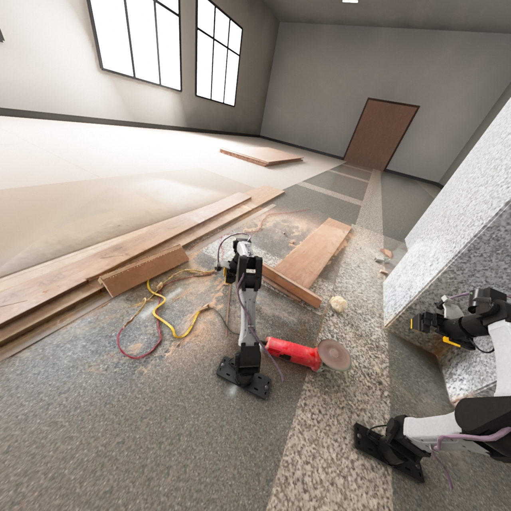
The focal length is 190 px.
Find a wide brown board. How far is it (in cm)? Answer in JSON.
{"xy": [323, 246], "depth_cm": 161.6}
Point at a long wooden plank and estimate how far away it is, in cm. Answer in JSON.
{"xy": [59, 278], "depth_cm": 85.3}
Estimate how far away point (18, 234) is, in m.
1.08
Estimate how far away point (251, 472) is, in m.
0.53
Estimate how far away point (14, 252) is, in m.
0.98
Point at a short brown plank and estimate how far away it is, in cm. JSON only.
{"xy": [121, 278], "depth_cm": 89.9}
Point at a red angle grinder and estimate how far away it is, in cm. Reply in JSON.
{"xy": [327, 353], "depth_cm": 74.1}
